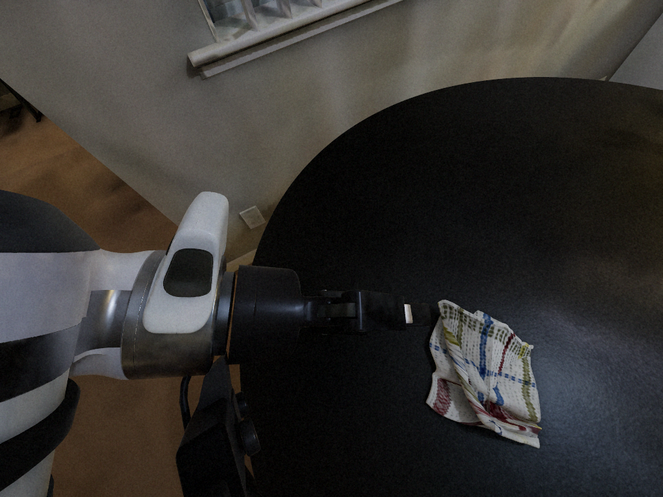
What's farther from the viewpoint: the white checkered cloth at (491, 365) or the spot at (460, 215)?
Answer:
The spot at (460, 215)
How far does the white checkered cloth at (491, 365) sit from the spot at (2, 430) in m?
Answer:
0.382 meters
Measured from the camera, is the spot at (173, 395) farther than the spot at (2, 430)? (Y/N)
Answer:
Y
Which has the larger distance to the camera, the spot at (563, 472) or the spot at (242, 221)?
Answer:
The spot at (242, 221)
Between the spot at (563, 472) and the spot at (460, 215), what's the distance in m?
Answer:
0.351 meters
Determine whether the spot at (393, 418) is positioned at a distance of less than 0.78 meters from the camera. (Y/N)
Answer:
Y
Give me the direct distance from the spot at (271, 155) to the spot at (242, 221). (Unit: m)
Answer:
0.327 meters
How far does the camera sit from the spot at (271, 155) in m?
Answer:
0.882 meters
